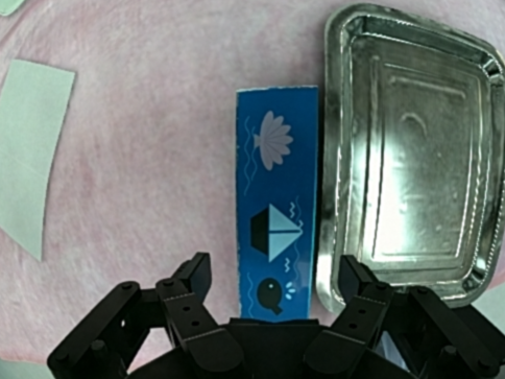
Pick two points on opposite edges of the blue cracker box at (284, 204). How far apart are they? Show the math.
Real size: about 4.6 cm
Edges: (236, 204), (316, 204)
Size in the image = 316 - 236 = 80 px
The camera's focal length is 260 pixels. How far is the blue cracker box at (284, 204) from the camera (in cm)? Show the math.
Distance from the camera = focal length * real size / size in the image = 260 * 4.6 / 80 = 14.9 cm
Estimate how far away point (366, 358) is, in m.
0.065
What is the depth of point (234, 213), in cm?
20.2
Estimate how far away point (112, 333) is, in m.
0.073
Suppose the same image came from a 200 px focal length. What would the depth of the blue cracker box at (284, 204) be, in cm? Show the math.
Distance from the camera = focal length * real size / size in the image = 200 * 4.6 / 80 = 11.5 cm
